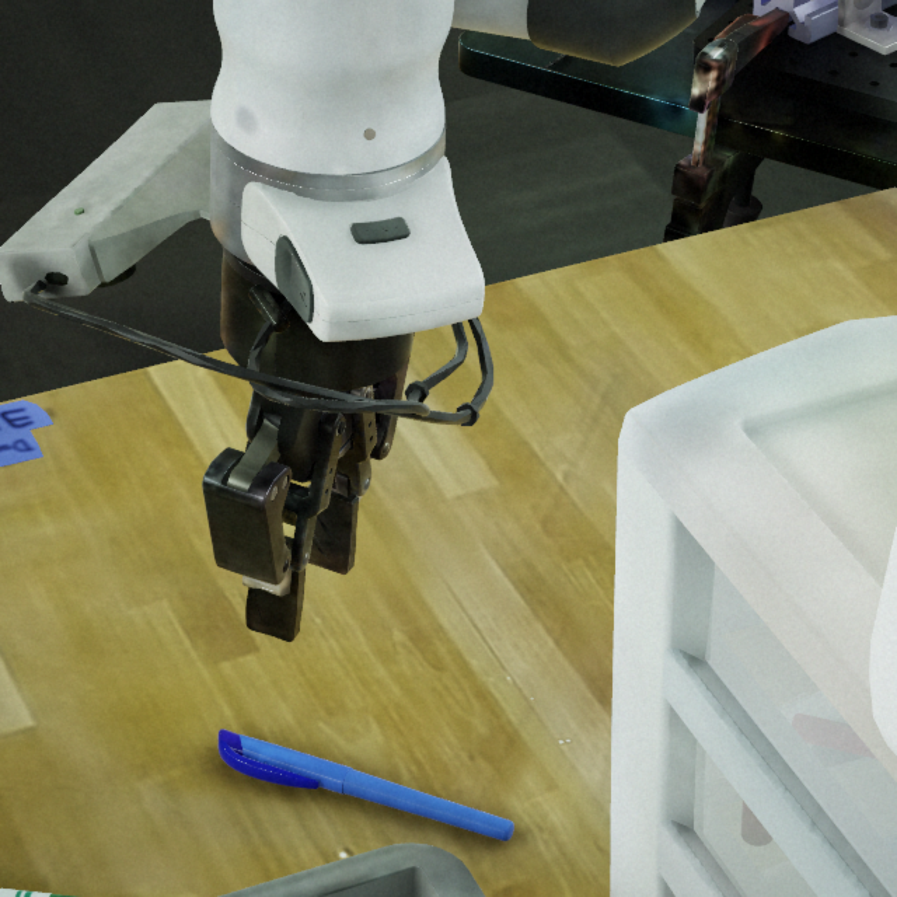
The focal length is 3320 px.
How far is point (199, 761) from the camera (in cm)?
140.8
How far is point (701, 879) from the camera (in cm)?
111.9
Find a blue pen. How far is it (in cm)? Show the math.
Position in the image: (363, 789)
Edge pixels: (345, 780), (514, 830)
Size in the image = sqrt((514 - 345)**2 + (830 - 780)**2) = 176 px
Real size ~ 7.6 cm
Distance from the camera = focal length * real size / size in the image = 3320 * 7.6 / 176 = 143.4 cm
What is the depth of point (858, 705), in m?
0.97
